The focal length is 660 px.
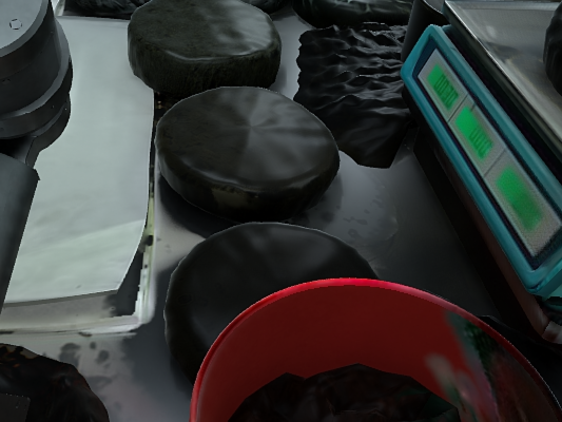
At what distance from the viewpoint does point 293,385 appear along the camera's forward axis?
35.1 cm

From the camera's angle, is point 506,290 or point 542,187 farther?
point 506,290

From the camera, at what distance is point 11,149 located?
1.034 feet

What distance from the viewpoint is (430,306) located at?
0.333m

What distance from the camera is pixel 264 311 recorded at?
31.9cm

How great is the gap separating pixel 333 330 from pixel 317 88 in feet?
1.733

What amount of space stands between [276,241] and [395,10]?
0.551 meters

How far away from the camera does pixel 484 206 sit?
1.800ft

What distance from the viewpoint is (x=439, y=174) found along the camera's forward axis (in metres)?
0.694

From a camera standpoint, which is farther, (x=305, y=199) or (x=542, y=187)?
(x=305, y=199)

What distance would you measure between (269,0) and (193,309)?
622mm

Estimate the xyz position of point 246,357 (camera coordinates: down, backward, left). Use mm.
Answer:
(74, -334, 18)

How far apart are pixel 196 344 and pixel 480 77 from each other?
355 millimetres

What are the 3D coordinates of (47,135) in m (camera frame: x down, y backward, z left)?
(-0.038, -0.327, 0.117)

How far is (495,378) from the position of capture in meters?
0.326

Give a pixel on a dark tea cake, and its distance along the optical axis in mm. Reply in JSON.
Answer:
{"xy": [247, 142], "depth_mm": 644}

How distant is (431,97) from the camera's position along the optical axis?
0.659 meters

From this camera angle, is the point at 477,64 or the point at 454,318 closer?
the point at 454,318
